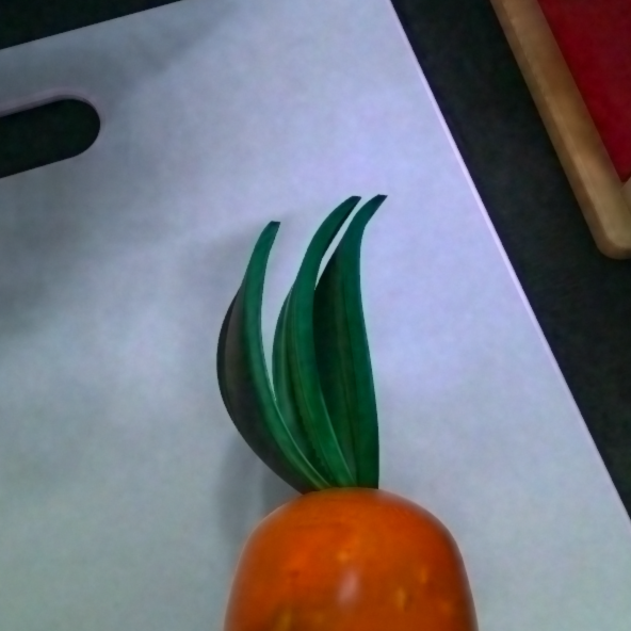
The actual distance between point (563, 196) and point (58, 431) is close to 6.2 inches.
Weighing point (334, 296) against point (305, 145) for camera distance, the nearer is point (334, 296).
Looking at point (327, 219) and point (505, 486), what sits nearer the lens is point (327, 219).
